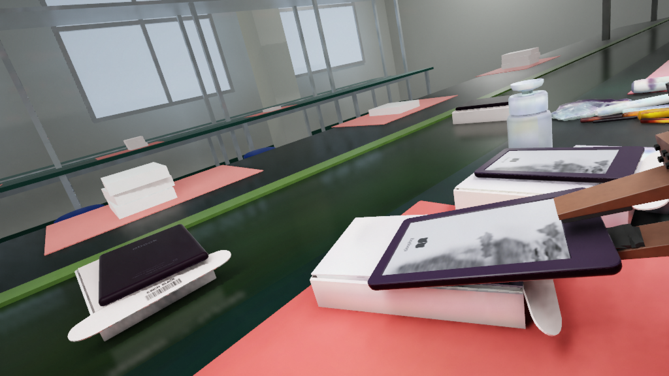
Input: In this picture, how far from the camera is pixel (287,328) in centimeters?
Output: In this image, the depth of pixel (287,328) is roughly 30.6 centimetres.
Input: More than 20 centimetres between the camera and pixel (280,309)?
Output: yes
Input: I want to know how far the white box near (196,277) is from the camera. I need it in centimeters.
Output: Seen from the camera, the white box near (196,277) lies at a depth of 38.6 centimetres.
Input: Distance of the white bottle near (531,115) from the lens in centimeters?
Output: In this image, the depth of the white bottle near (531,115) is roughly 48.8 centimetres.
Input: Identify whichever of pixel (221,199) and pixel (387,360) lies farther from the camera.
Output: Of pixel (221,199) and pixel (387,360), the more remote from the camera is pixel (221,199).
Input: Pixel (430,361) is how far from the camera in centimeters?
Output: From the lens, pixel (430,361) is about 23.9 centimetres away.
